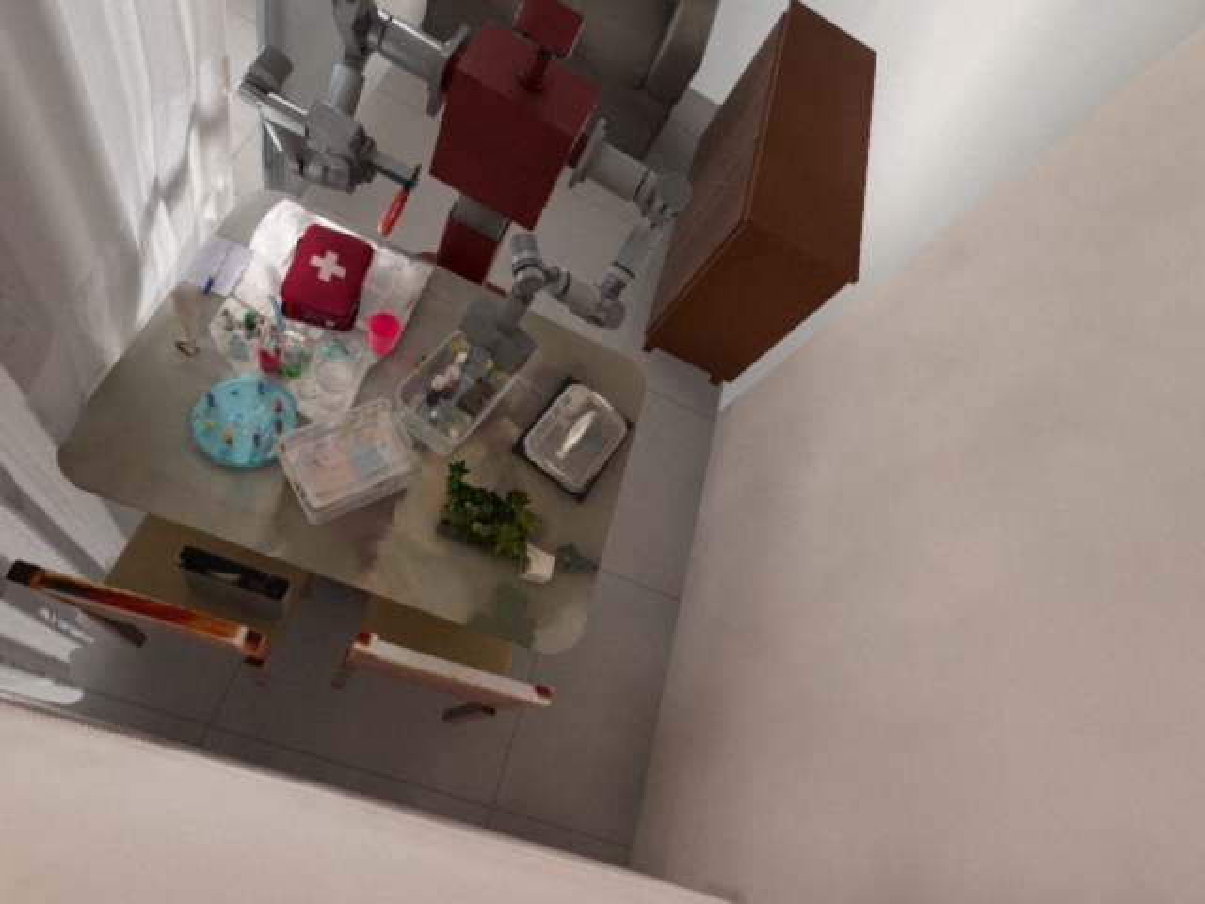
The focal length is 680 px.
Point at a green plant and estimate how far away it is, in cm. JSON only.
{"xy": [499, 528], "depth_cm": 142.5}
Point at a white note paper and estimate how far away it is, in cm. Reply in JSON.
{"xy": [211, 247], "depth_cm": 149.4}
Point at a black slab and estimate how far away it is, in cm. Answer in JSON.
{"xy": [528, 460], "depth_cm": 158.1}
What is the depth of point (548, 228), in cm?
291.6
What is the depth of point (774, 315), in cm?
247.4
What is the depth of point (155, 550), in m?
1.486
